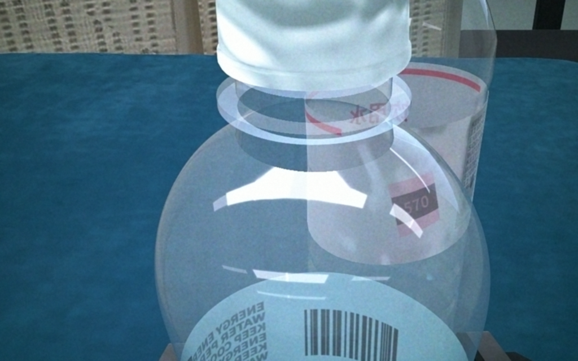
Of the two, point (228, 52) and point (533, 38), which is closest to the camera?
point (228, 52)
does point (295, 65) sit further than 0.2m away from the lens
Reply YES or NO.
NO
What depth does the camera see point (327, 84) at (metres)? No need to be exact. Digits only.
0.09
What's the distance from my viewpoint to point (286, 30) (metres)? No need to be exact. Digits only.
0.09
